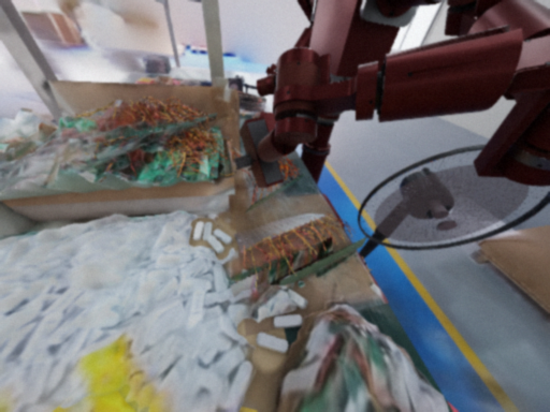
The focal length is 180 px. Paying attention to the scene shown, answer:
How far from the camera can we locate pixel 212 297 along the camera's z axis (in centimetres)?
35.8

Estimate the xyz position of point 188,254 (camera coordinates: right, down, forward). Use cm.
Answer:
(-18.9, 10.7, 40.0)

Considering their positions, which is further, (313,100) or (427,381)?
(427,381)

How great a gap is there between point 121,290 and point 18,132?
60.7 centimetres

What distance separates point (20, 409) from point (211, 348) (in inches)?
8.87

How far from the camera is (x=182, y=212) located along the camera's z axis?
0.484m

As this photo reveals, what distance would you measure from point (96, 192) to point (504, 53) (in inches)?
26.29

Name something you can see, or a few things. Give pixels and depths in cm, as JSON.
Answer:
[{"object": "white oblong block", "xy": [292, 319], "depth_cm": 35.1}, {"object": "shallow carton", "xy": [206, 205], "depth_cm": 52.9}]

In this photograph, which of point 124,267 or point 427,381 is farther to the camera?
point 124,267

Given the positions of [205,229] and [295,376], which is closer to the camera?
[295,376]

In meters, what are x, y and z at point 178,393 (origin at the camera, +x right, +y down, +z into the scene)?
(-0.140, 0.273, 0.266)

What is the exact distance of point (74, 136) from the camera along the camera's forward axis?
14.64 inches

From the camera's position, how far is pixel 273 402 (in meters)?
0.275

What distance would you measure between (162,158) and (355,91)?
420 millimetres

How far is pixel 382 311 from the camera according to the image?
0.389 metres

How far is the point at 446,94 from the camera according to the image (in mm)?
169

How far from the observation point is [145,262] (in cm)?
37.7

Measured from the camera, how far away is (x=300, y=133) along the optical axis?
0.232 m
